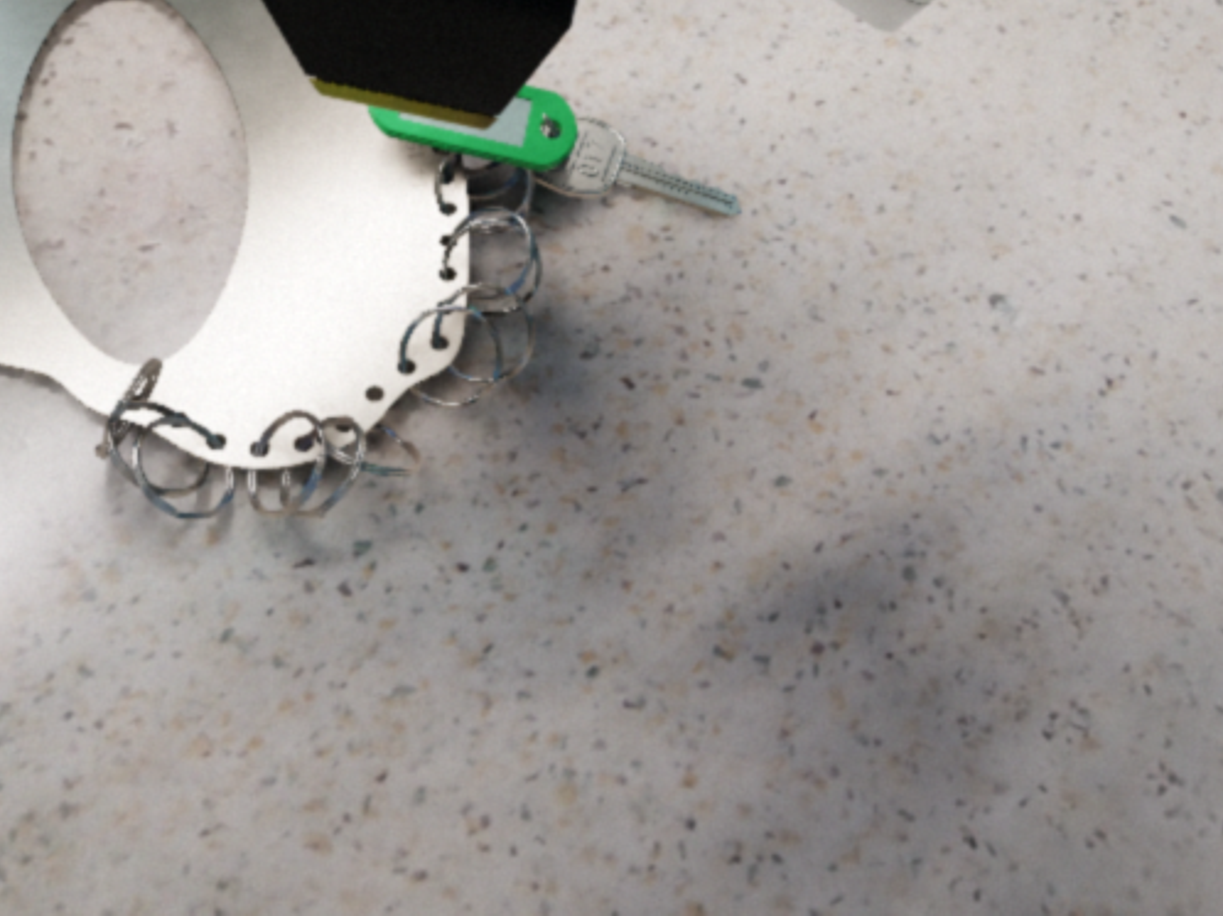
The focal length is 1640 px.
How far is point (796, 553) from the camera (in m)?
0.363
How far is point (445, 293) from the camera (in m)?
0.375
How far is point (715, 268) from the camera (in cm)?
40.3
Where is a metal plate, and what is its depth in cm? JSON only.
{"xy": [352, 236], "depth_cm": 37.9}
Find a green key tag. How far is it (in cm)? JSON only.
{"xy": [585, 143], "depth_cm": 41.3}
